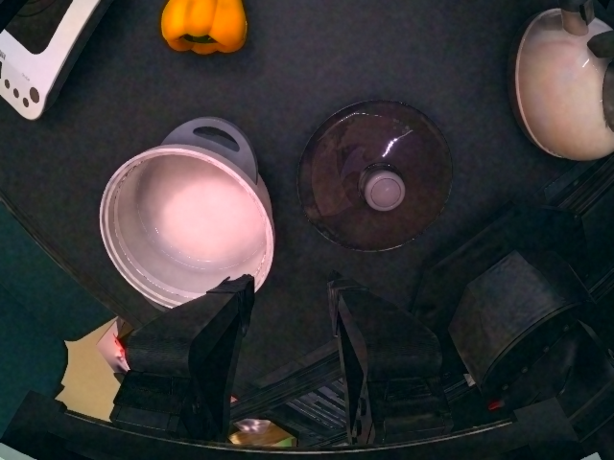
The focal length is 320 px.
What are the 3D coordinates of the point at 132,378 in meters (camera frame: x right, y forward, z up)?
(-0.046, 0.069, -0.040)

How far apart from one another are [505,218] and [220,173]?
21.7 centimetres

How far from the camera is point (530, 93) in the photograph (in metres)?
0.166

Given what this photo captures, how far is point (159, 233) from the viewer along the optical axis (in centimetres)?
23.7

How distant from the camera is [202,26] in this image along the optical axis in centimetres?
13.2

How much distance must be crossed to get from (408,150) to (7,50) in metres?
0.307

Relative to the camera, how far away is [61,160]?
0.682 feet

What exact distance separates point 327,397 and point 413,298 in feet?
0.581

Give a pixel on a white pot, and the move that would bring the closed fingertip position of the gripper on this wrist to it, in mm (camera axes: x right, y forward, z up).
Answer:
(196, 228), offset (-79, 85, 25)

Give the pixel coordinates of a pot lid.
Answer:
(361, 153)

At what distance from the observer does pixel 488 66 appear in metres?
0.183

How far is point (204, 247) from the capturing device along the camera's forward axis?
0.804 ft

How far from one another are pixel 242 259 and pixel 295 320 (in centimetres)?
8.6

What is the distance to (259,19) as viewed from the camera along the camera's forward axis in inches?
6.74

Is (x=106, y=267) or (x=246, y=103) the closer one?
(x=246, y=103)

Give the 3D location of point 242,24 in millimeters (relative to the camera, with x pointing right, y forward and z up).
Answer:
(-35, 144, 111)

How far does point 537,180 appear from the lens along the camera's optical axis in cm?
22.5

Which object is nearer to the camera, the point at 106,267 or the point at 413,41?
the point at 413,41
